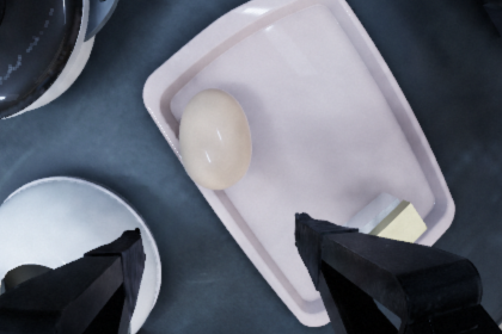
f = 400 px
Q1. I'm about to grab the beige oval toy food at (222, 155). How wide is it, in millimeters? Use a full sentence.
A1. The beige oval toy food at (222, 155) has a width of 40 millimeters.

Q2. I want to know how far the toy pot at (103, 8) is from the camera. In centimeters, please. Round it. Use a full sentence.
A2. The toy pot at (103, 8) sits 19 centimeters from the camera.

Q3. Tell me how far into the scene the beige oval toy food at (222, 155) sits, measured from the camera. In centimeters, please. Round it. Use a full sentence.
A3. In camera coordinates, the beige oval toy food at (222, 155) has a depth of 21 centimeters.

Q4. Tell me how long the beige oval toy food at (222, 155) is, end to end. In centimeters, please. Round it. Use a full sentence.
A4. The real-world length of the beige oval toy food at (222, 155) comes to approximately 6 centimeters.

